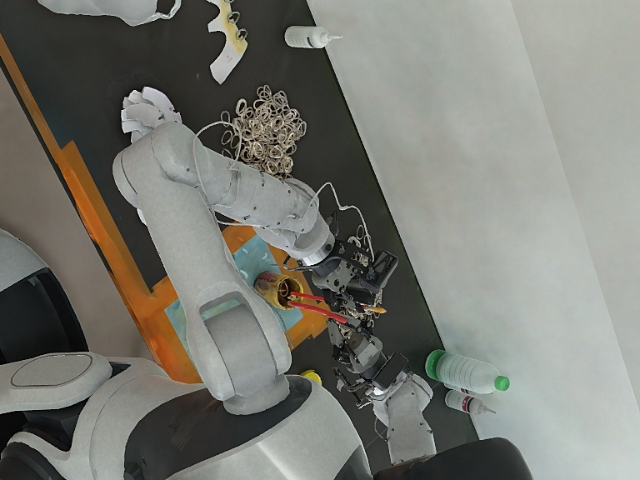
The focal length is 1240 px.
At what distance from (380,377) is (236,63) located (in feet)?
2.06

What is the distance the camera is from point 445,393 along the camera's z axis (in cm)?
273.4

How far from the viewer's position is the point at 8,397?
206.8 centimetres

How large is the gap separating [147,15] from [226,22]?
0.647 feet

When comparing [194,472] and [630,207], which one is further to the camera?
[630,207]

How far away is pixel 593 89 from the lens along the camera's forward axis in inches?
77.20

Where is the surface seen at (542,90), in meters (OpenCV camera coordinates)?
(0.369, -0.248, 2.045)

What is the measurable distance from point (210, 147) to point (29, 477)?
67.3cm

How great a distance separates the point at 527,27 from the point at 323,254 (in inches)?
19.47

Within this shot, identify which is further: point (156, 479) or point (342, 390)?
point (342, 390)

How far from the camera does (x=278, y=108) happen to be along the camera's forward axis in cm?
233.0

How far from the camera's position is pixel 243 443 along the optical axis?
65.82 inches

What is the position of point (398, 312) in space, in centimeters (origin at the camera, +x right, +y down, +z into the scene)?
(16.6, 15.4, 260.9)

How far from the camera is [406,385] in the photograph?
2.29 m

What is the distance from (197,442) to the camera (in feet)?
5.72

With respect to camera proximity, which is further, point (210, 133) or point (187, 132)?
point (210, 133)

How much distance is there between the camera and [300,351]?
2.45m
